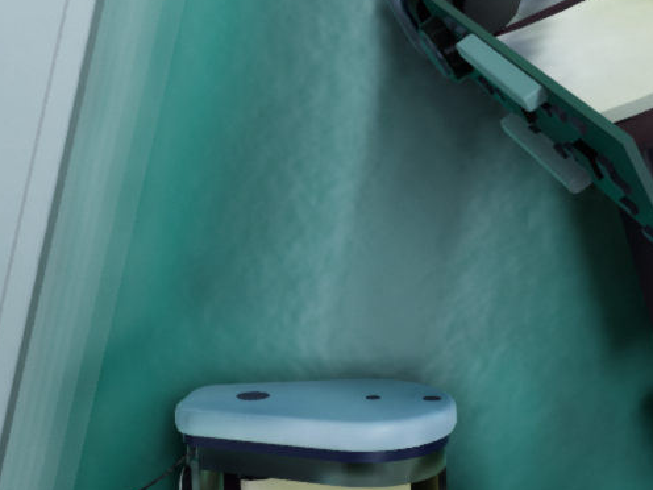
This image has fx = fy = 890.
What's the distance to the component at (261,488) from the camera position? 4.9 in
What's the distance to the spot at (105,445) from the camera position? 5.0 in
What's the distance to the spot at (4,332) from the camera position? 4.9 in
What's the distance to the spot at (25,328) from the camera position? 4.9 in
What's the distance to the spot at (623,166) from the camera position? 3.1 in
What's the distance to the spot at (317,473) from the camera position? 4.3 in
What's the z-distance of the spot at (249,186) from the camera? 4.9 in
